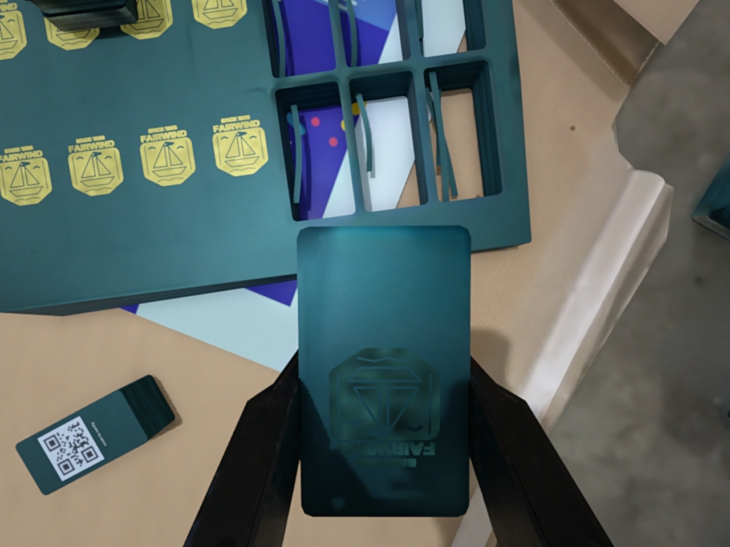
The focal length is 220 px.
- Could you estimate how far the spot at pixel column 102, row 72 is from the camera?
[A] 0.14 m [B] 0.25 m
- A
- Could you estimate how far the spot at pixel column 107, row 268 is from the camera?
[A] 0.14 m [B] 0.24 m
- A
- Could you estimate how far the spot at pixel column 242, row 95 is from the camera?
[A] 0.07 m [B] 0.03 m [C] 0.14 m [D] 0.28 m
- C
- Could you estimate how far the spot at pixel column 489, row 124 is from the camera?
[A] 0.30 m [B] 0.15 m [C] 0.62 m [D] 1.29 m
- B
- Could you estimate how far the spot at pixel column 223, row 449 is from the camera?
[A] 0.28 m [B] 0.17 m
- B
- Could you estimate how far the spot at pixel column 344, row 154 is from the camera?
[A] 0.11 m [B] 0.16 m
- B
